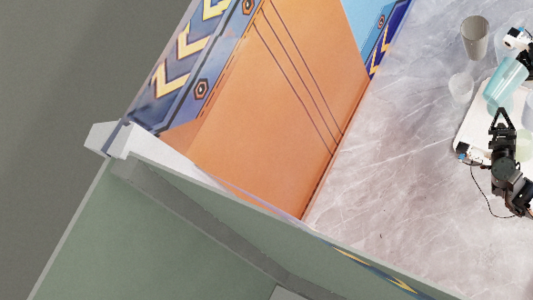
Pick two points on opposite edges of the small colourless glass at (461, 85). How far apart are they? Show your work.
True size ~ 9.0 cm
Opposite edges: (461, 72), (461, 103)
Apparent size = 103 - 72 = 31 px
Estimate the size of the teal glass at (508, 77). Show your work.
True size ~ 12.9 cm
Opposite edges: (490, 105), (519, 61)
Apparent size = sqrt((519 - 490)**2 + (105 - 61)**2) = 53 px
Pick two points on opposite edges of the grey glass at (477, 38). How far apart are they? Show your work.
True size ~ 7.6 cm
Opposite edges: (462, 38), (488, 38)
Apparent size = 488 - 462 = 26 px
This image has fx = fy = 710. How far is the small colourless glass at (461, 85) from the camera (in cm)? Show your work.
Depth = focal length * true size / apparent size = 710 * 9.0 / 31 = 206.1 cm
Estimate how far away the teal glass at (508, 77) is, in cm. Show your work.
Depth = focal length * true size / apparent size = 710 * 12.9 / 53 = 172.8 cm
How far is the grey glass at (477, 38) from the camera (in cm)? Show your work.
Depth = focal length * true size / apparent size = 710 * 7.6 / 26 = 207.5 cm
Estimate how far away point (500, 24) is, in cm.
219.1
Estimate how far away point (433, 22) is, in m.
2.241
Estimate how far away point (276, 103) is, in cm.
172.1
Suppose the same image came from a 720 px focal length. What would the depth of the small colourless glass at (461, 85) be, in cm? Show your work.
Depth = focal length * true size / apparent size = 720 * 9.0 / 31 = 209.0 cm
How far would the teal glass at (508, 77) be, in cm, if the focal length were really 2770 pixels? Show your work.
Depth = focal length * true size / apparent size = 2770 * 12.9 / 53 = 674.2 cm
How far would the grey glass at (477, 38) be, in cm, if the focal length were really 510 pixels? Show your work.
Depth = focal length * true size / apparent size = 510 * 7.6 / 26 = 149.1 cm
